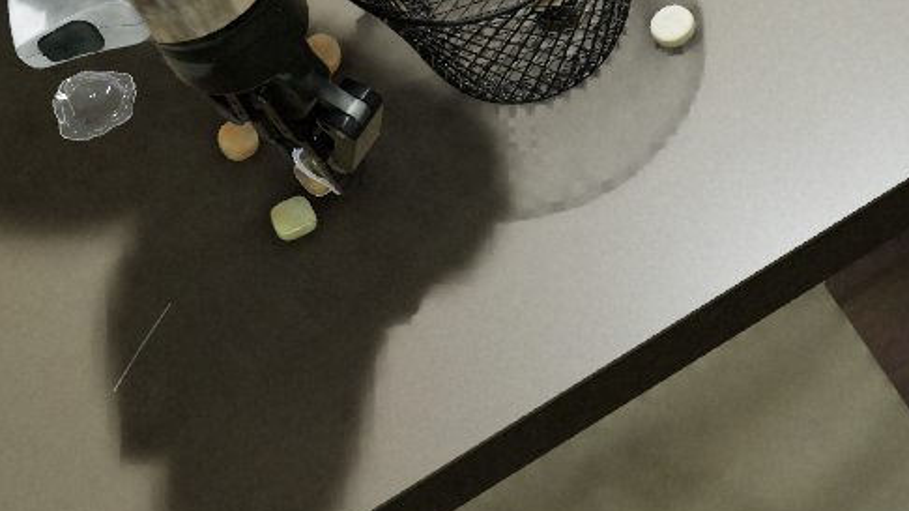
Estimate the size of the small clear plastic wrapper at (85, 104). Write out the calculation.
Physical size ≈ 4.9 cm
Opposite edges: (54, 113), (134, 91)
Apparent size = √((134 − 54)² + (113 − 91)²) = 83 px
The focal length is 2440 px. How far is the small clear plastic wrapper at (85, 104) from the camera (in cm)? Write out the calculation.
Distance = focal length × physical size ÷ apparent size = 2440 × 4.9 ÷ 83 = 144.0 cm
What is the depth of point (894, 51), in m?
1.26
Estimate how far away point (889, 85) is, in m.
1.25
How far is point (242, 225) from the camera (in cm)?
132.2
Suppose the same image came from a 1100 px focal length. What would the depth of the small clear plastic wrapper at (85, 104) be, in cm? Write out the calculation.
Distance = focal length × physical size ÷ apparent size = 1100 × 4.9 ÷ 83 = 64.9 cm
